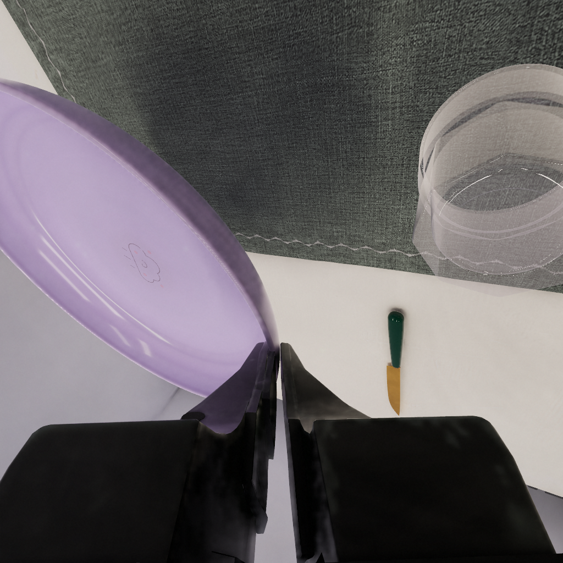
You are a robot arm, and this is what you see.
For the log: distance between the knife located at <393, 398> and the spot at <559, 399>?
6.4 inches
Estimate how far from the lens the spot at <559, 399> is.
11.3 inches
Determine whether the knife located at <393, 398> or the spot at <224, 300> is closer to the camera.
the spot at <224, 300>
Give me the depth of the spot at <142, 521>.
1.2 inches
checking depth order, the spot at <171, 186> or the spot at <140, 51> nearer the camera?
the spot at <171, 186>
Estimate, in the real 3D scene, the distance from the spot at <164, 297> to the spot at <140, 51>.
7.5 inches
